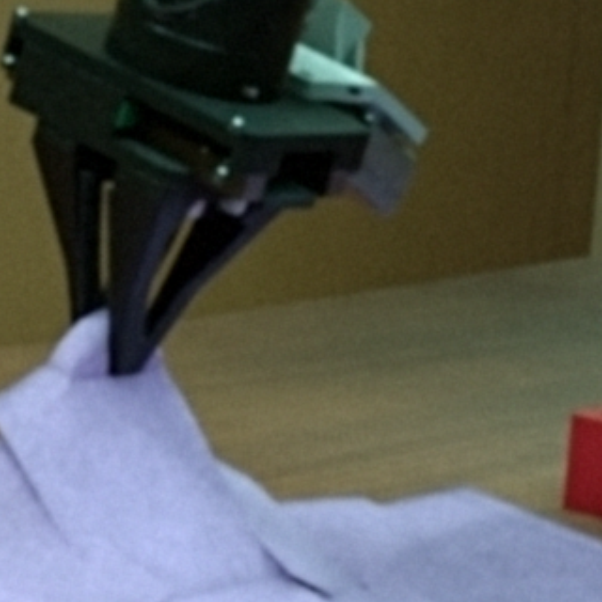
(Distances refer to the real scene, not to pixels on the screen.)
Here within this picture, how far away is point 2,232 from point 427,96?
358 mm

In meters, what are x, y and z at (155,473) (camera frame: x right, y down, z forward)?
(-0.046, 0.054, 1.019)

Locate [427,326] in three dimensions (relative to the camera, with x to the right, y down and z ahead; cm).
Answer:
(6.6, 1.3, 167.6)

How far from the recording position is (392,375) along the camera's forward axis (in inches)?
60.47

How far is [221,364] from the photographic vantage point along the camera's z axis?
5.014 ft

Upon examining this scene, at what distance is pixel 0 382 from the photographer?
4.733 ft

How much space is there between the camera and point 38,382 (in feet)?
3.286

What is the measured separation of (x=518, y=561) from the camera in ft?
3.834

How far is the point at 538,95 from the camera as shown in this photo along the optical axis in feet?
6.178

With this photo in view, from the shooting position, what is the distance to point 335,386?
149.7 centimetres

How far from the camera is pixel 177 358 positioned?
153.3 cm

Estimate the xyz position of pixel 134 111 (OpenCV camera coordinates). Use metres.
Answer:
(-0.050, -0.057, 0.971)

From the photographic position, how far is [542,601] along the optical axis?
3.665 feet
